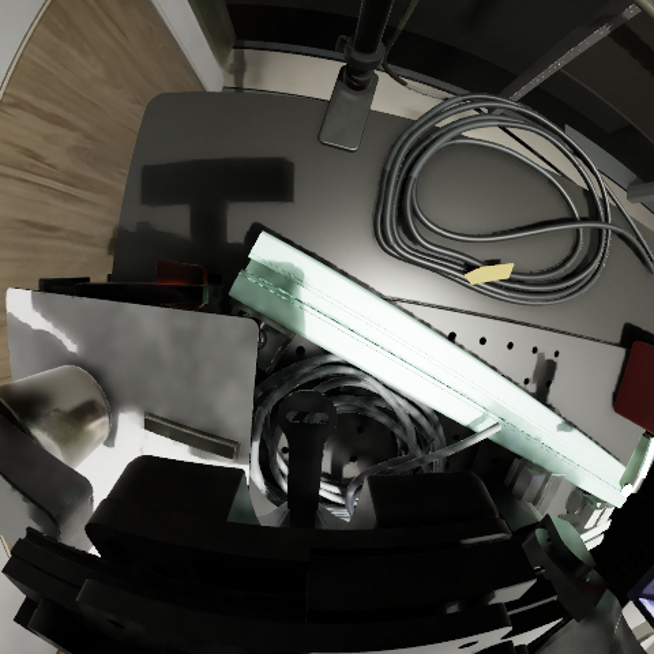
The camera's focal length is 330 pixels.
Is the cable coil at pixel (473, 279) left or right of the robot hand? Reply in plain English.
Relative to the gripper, the cable coil at pixel (473, 279) is on the right.
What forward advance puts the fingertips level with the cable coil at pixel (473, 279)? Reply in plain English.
In the pointing direction, the distance still to close between the jaws and the cable coil at pixel (473, 279) is 10.1 cm.
